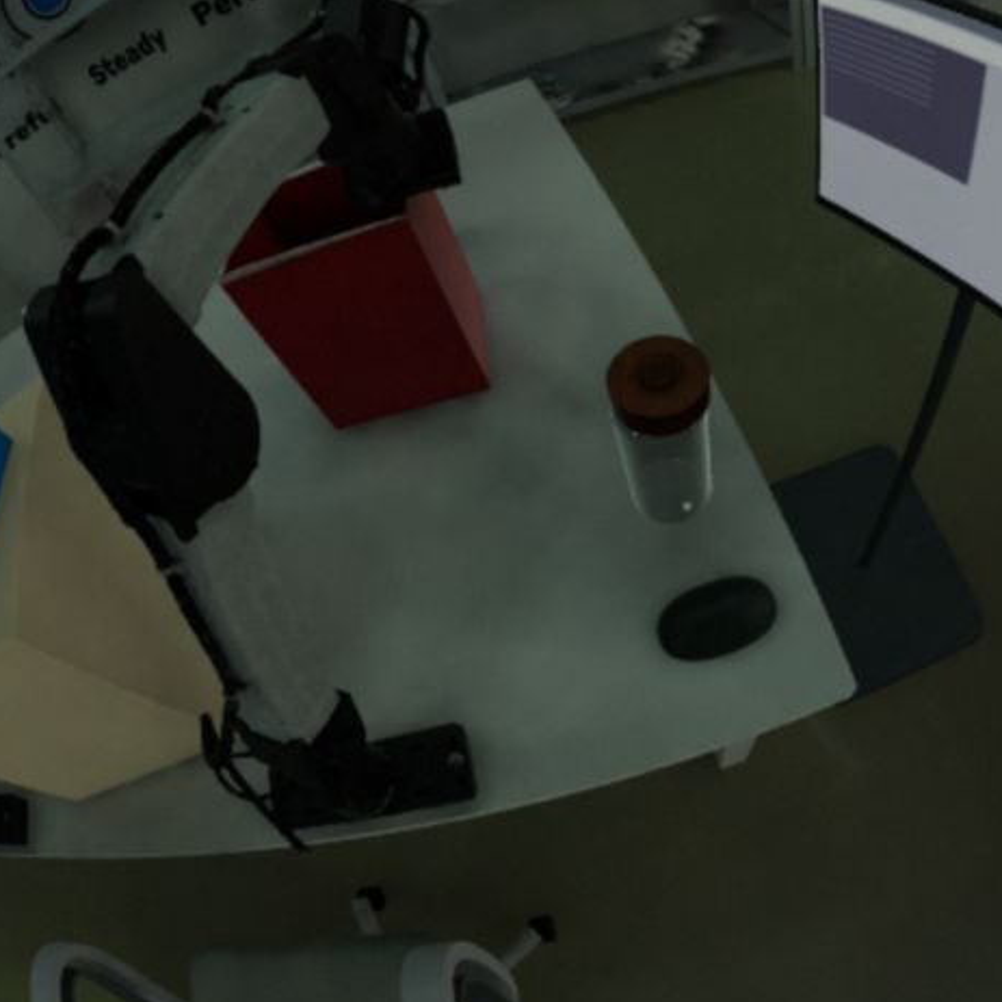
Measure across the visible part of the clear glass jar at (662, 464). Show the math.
Actual span ≈ 7.5 cm
Opposite edges: (623, 464), (709, 464)
Span in the image = 709 - 623 = 86 px
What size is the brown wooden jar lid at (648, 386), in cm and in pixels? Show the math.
Actual span ≈ 7.8 cm
Opposite edges: (605, 386), (709, 386)
Span in the image = 709 - 605 = 104 px
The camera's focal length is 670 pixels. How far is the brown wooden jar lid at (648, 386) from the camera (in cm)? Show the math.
Distance from the camera = focal length · actual span / span in the image = 670 · 7.8 / 104 = 50.2 cm
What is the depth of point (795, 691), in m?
0.49
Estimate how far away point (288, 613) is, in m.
0.40
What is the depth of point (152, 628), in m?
0.56
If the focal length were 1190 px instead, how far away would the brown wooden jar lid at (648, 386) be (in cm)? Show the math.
Distance from the camera = focal length · actual span / span in the image = 1190 · 7.8 / 104 = 89.2 cm
